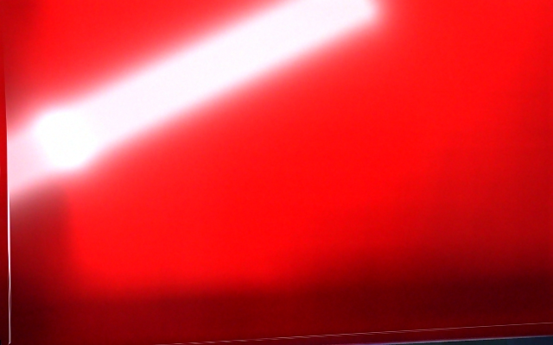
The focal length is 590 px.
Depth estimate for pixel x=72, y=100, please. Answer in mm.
It's 33 millimetres away.
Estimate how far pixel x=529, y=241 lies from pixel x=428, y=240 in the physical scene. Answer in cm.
Straight line: 0.6 centimetres.
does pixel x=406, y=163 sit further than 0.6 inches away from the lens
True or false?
True.
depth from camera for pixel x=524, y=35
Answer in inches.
About 1.3 inches.
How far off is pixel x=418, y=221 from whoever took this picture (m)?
The camera is 0.033 metres from pixel x=418, y=221.
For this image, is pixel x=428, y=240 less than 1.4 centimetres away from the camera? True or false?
False.
